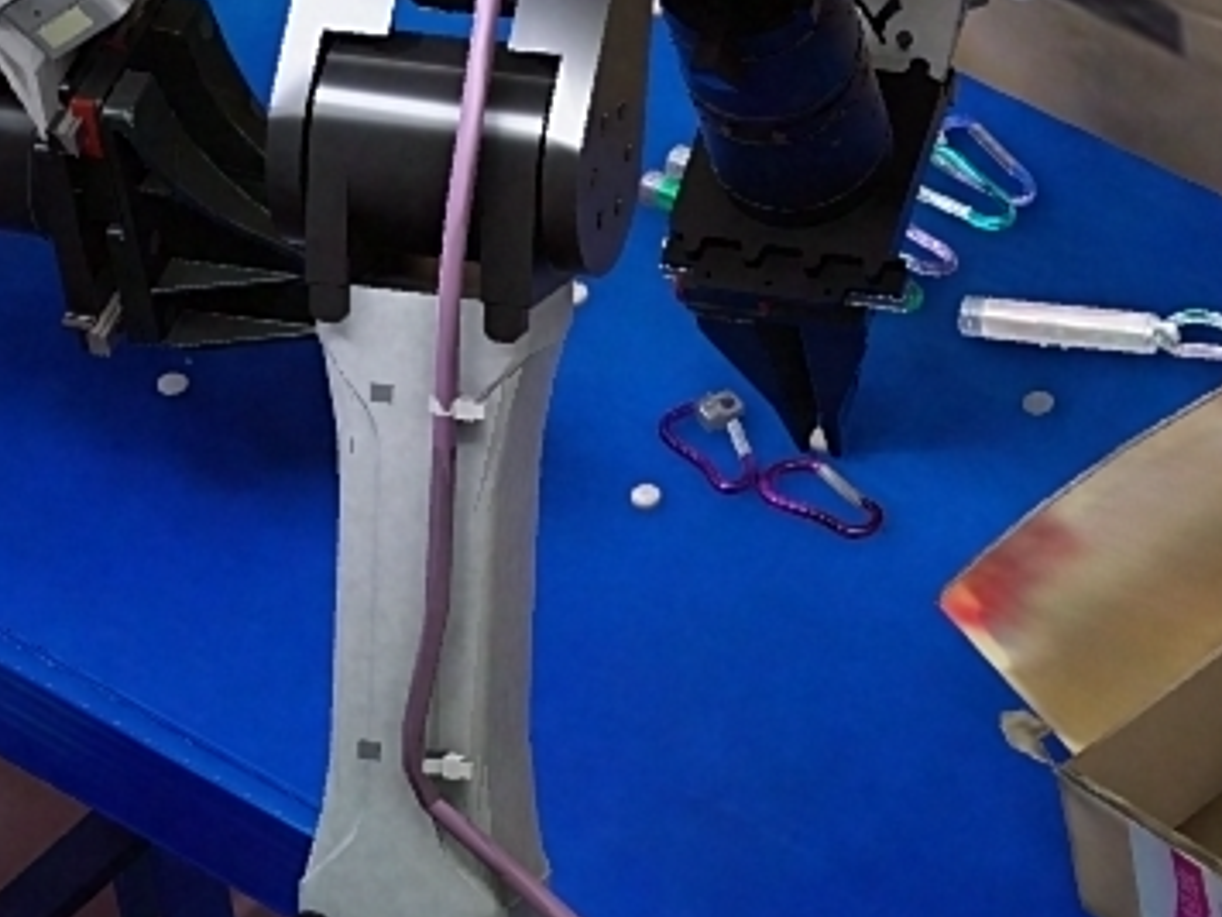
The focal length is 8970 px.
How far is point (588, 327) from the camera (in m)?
2.952
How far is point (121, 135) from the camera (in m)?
2.763
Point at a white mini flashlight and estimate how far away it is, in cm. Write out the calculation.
Location: (1120, 331)
Edges: (961, 316), (1180, 337)
Apparent size = sqrt((1180 - 961)^2 + (337 - 316)^2) = 220 px
Physical size ≈ 7.2 cm
Depth = focal length * physical size / apparent size = 8970 * 7.2 / 220 = 293.6 cm
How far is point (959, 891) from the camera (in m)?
2.749
